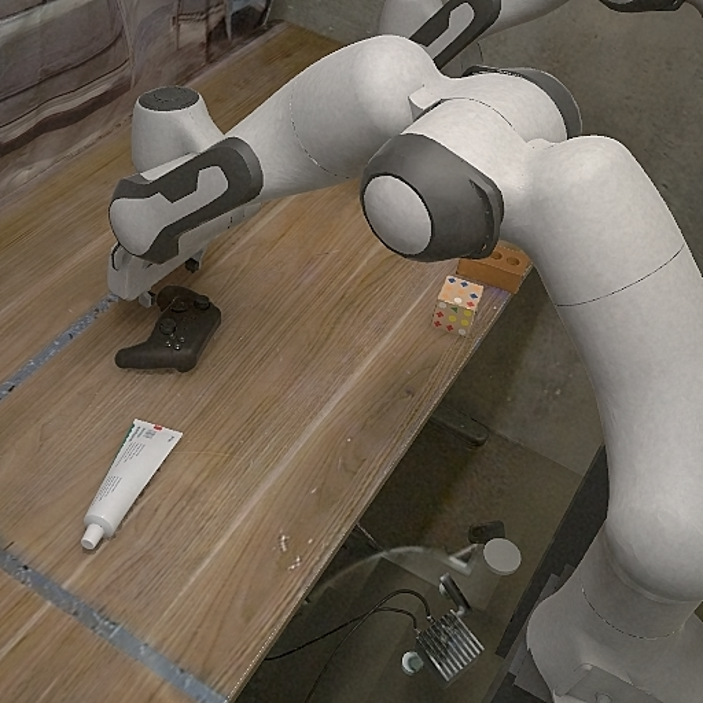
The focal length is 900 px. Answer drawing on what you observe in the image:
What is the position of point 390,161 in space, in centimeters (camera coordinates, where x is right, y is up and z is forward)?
(2.9, 14.3, 68.0)

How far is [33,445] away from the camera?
1093mm

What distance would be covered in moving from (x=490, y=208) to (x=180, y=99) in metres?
0.502

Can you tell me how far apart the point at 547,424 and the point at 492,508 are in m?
0.252

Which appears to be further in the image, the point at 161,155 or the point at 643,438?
the point at 161,155

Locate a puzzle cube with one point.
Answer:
(463, 308)

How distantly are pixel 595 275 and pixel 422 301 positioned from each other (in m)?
0.696

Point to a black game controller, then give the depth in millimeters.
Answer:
(176, 323), 1196 millimeters

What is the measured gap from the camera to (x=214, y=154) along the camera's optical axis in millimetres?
849

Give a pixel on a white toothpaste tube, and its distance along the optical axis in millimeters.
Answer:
(128, 462), 1063 millimeters

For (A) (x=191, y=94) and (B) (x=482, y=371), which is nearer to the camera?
(A) (x=191, y=94)

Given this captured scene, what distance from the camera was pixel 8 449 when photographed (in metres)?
1.084

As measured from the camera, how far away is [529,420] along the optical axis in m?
2.259

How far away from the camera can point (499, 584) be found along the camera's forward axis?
203.1cm

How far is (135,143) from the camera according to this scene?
1.045 m

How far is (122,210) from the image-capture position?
961 millimetres

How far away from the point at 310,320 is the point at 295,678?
88.2 centimetres

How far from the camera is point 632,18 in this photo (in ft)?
5.135

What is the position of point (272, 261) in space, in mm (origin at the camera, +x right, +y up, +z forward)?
(-120, 137, 1377)

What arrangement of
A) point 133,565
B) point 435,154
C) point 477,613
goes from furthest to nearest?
point 477,613 > point 133,565 > point 435,154
